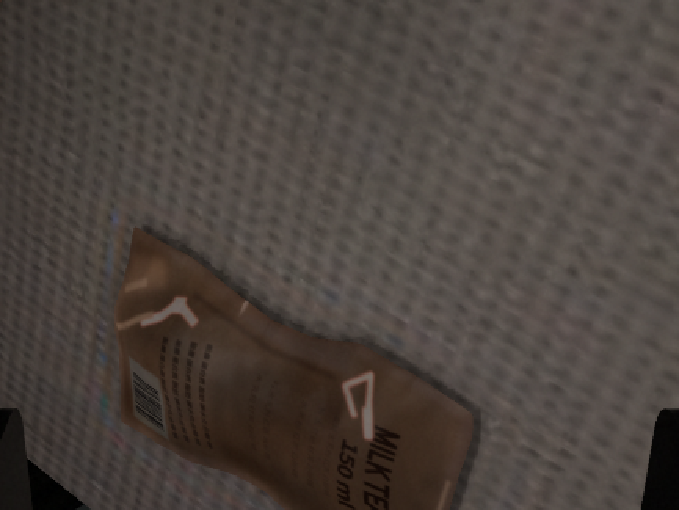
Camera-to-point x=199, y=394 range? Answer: 0.517 m.
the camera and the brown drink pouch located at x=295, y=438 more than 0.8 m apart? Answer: No.
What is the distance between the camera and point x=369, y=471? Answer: 0.479 m.
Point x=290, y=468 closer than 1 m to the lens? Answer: Yes.
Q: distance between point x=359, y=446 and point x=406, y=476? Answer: 0.023 m.
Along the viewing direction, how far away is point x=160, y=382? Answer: 0.529 m.
